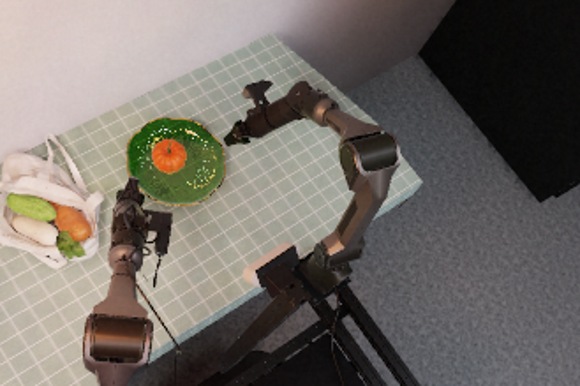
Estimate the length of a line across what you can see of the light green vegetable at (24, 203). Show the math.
Actual size ≈ 11.9 cm
Opposite edges: (7, 197), (56, 215)
Size in the image = sqrt((56 - 7)^2 + (215 - 197)^2) = 52 px
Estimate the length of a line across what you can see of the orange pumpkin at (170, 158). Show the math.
Actual size ≈ 8.3 cm
Opposite edges: (156, 144), (181, 169)
Size in the image = sqrt((181 - 156)^2 + (169 - 144)^2) = 35 px
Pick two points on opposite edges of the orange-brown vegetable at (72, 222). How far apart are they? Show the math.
Actual size ≈ 9.0 cm
Opposite edges: (57, 211), (89, 235)
Size in the image = sqrt((89 - 57)^2 + (235 - 211)^2) = 40 px
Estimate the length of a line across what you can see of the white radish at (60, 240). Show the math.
Actual size ≈ 18.1 cm
Opposite edges: (15, 216), (86, 254)
Size in the image = sqrt((86 - 15)^2 + (254 - 216)^2) = 81 px
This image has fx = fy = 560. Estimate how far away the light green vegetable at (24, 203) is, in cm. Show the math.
Distance = focal length * actual size / size in the image = 560 * 11.9 / 52 = 128.2 cm
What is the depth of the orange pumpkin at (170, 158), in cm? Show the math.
Distance = focal length * actual size / size in the image = 560 * 8.3 / 35 = 132.8 cm
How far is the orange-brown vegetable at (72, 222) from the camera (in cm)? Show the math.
Distance = focal length * actual size / size in the image = 560 * 9.0 / 40 = 126.0 cm
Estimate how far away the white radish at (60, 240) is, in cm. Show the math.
Distance = focal length * actual size / size in the image = 560 * 18.1 / 81 = 125.1 cm
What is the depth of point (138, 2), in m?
1.167
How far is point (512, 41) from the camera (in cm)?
225.7
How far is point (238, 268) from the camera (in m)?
1.372
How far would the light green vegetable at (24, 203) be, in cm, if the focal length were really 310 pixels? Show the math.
Distance = focal length * actual size / size in the image = 310 * 11.9 / 52 = 70.9 cm
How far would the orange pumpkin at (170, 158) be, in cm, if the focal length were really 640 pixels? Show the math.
Distance = focal length * actual size / size in the image = 640 * 8.3 / 35 = 151.8 cm
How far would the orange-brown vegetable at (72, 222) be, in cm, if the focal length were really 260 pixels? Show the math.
Distance = focal length * actual size / size in the image = 260 * 9.0 / 40 = 58.5 cm
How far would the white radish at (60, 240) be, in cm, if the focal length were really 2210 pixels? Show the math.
Distance = focal length * actual size / size in the image = 2210 * 18.1 / 81 = 493.8 cm
